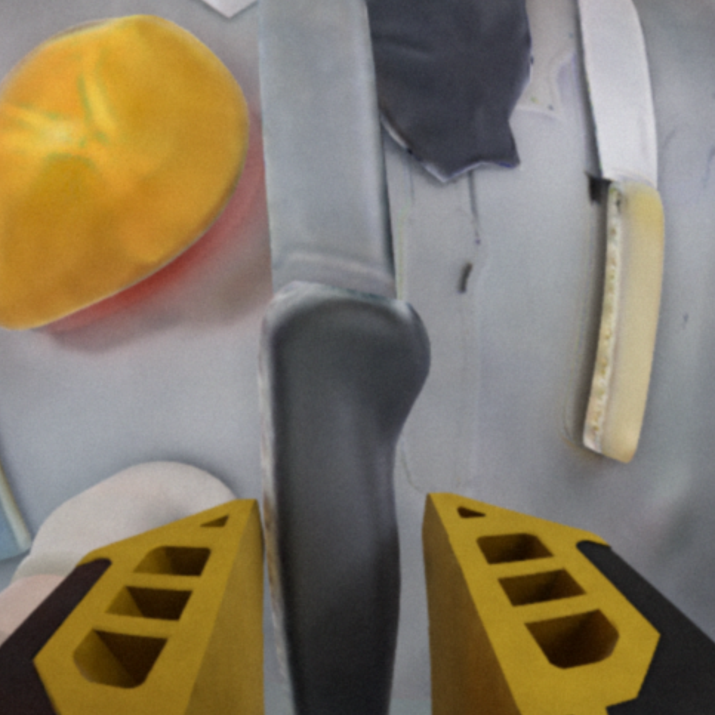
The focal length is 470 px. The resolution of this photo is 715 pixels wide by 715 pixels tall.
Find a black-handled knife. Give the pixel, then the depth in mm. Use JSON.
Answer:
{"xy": [321, 561], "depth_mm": 88}

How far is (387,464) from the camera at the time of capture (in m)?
0.091

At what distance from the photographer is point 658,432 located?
0.215m

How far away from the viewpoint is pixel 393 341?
8.7 cm

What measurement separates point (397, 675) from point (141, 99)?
0.298 metres

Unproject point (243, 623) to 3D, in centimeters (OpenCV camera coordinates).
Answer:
(-1.8, 4.3, 6.5)

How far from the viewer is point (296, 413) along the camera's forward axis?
0.085 meters

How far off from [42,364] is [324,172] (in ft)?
0.621

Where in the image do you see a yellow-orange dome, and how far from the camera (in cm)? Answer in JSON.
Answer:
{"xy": [170, 145], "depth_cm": 15.2}

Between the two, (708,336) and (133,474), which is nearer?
(133,474)

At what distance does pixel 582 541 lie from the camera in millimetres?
66

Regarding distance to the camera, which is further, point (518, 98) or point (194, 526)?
point (518, 98)

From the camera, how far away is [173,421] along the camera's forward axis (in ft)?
0.665

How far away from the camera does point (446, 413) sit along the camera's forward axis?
8.21 inches

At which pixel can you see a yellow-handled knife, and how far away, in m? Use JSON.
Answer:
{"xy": [637, 148], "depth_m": 0.198}

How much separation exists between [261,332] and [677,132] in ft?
0.875

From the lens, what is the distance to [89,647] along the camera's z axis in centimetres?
4.3

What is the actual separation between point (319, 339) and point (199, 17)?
218 millimetres

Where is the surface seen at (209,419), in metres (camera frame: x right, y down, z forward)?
(-0.067, 0.028, 0.204)

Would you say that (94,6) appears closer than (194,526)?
No
